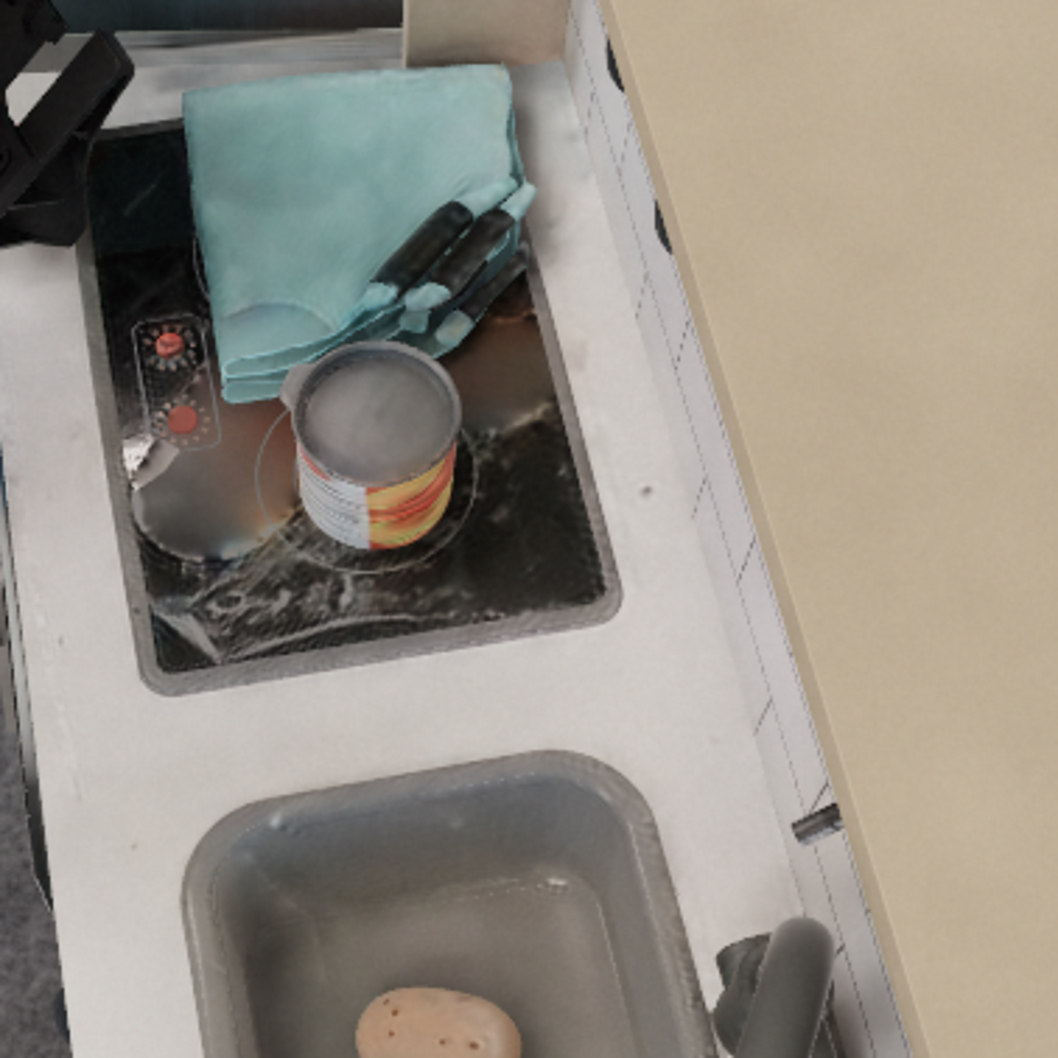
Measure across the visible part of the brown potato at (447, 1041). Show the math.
Physical size ≈ 6.3 cm
Edge pixels: (355, 1041), (520, 1041)
Size in pixels = 520 − 355 = 165 px
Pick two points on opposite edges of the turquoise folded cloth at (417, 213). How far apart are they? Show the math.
Physical size ≈ 14.5 cm
Edge pixels: (201, 248), (537, 195)
Size in pixels = √((537 − 201)² + (248 − 195)²) = 340 px
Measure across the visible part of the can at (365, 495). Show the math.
Physical size ≈ 6.0 cm
Edge pixels: (299, 495), (449, 495)
Size in pixels = 449 − 299 = 150 px
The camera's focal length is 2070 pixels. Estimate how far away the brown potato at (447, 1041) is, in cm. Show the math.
Distance from the camera = focal length × physical size / size in pixels = 2070 × 6.3 / 165 = 79.0 cm
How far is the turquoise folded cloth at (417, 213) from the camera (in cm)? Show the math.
Distance from the camera = focal length × physical size / size in pixels = 2070 × 14.5 / 340 = 88.3 cm
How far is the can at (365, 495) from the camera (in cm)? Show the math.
Distance from the camera = focal length × physical size / size in pixels = 2070 × 6.0 / 150 = 82.8 cm
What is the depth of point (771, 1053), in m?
0.598
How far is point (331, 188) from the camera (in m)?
0.894
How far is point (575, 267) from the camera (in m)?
0.904
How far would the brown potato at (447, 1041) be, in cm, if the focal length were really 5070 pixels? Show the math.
Distance from the camera = focal length × physical size / size in pixels = 5070 × 6.3 / 165 = 193.6 cm
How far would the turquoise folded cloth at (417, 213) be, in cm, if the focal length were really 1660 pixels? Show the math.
Distance from the camera = focal length × physical size / size in pixels = 1660 × 14.5 / 340 = 70.8 cm
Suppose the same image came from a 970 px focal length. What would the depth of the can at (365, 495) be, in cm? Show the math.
Distance from the camera = focal length × physical size / size in pixels = 970 × 6.0 / 150 = 38.8 cm
